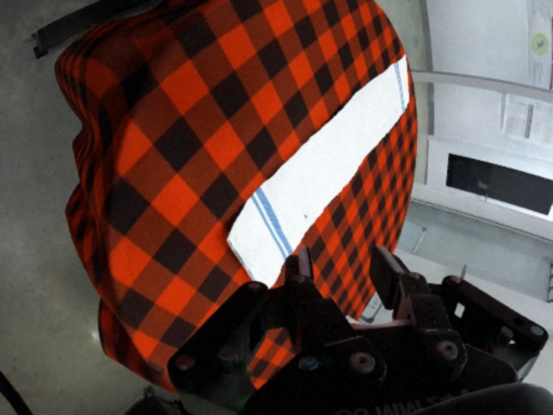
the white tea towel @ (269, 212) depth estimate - 388 millimetres
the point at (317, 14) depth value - 353 millimetres
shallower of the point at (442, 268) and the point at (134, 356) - the point at (134, 356)
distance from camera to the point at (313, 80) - 387 millimetres
